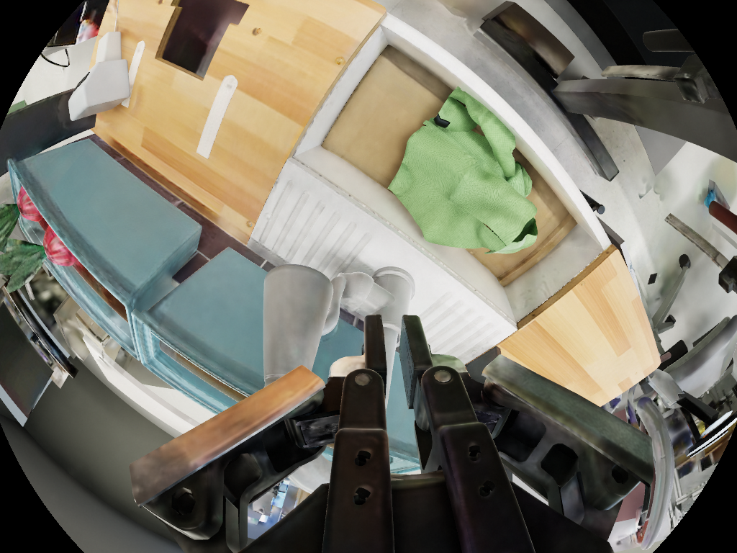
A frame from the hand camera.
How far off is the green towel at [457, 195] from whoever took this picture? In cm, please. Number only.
25.8

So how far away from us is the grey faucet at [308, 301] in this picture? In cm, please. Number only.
12.7

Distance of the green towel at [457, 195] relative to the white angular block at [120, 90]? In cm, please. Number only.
41.9

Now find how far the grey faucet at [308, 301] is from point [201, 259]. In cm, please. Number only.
19.0

